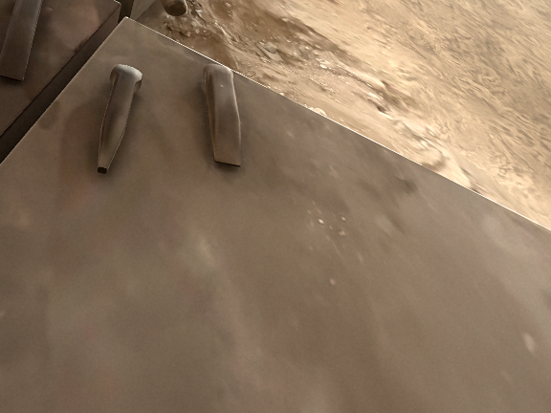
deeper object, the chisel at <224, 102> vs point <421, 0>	point <421, 0>
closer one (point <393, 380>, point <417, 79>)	point <393, 380>
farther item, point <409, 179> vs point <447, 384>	point <409, 179>
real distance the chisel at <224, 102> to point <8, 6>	20.1 cm
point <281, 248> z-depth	37.0 cm
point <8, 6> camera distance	43.2 cm
